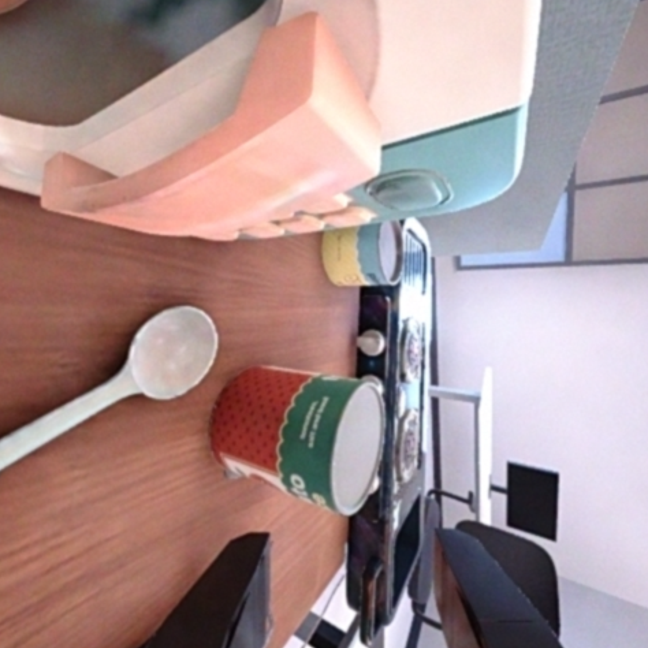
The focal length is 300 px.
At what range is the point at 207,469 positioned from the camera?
0.600ft

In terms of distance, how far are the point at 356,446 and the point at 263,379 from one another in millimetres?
64

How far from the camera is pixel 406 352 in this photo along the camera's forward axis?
344mm

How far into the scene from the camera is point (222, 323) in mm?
184

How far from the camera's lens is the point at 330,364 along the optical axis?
0.291 m

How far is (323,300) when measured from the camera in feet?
0.902

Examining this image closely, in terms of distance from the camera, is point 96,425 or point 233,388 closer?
point 96,425

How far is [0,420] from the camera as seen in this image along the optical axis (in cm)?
11.2

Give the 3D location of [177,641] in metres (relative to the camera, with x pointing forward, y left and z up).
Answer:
(0.070, 0.030, -0.065)

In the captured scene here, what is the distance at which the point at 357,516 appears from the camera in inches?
13.05

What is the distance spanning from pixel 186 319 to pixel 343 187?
120 mm

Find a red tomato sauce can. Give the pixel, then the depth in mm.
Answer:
(334, 436), 139 mm

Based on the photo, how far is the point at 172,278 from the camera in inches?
6.16

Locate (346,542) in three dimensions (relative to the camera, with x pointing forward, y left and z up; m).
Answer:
(0.338, -0.027, -0.228)

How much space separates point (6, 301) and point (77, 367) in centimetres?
3.2

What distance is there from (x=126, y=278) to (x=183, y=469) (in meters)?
0.102

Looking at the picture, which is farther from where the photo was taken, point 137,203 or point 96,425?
point 96,425
